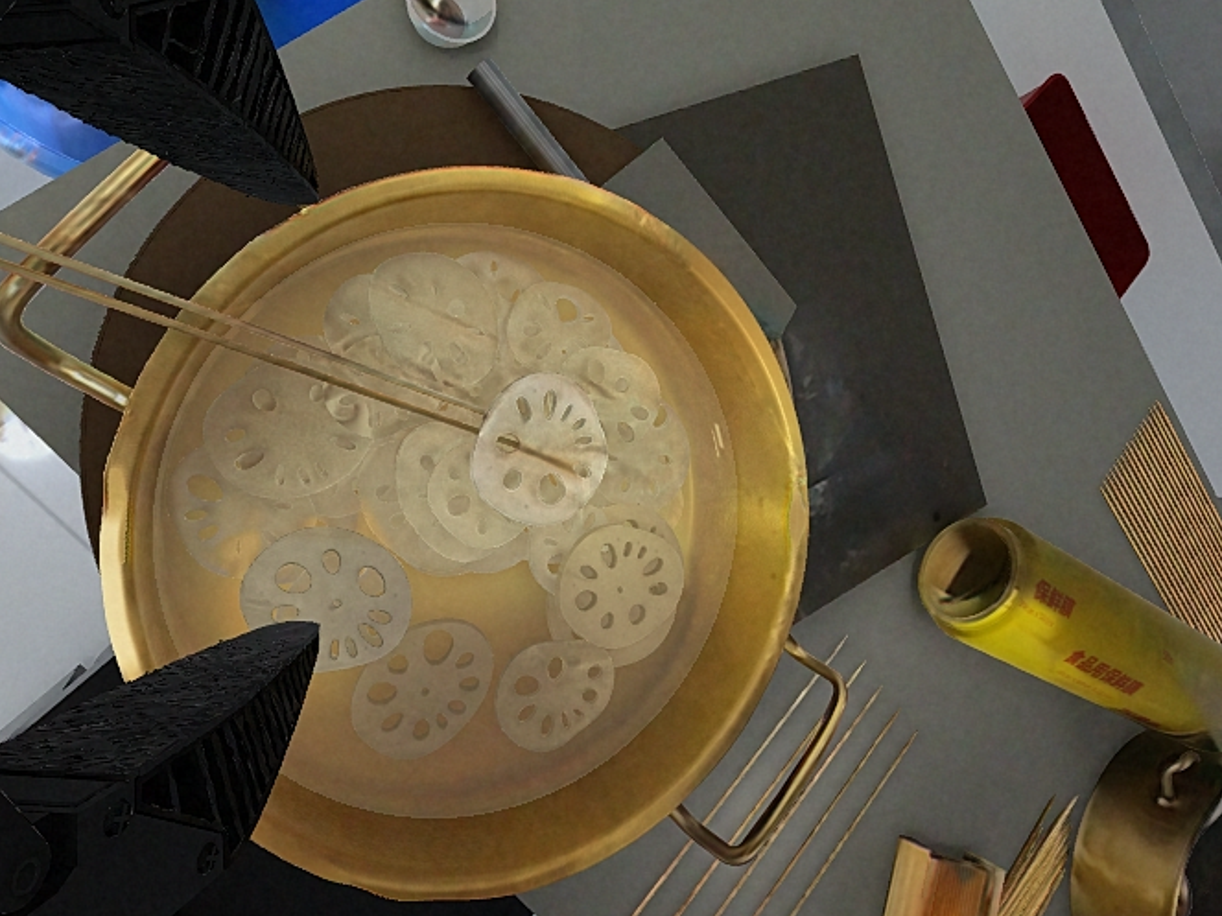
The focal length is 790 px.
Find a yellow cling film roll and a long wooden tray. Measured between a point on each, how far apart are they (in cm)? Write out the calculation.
Yellow cling film roll: at (1075, 623), depth ≈ 61.3 cm
Long wooden tray: at (918, 904), depth ≈ 63.3 cm
Offset across the image ≈ 25.7 cm
Depth offset = 63.3 − 61.3 = 2.0 cm
Total distance = √(offset across the image² + depth offset²) = √(25.7² + 2.0²) = 25.8 cm
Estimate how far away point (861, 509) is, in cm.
63.3
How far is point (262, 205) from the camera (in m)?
0.382
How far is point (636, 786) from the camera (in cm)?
38.2
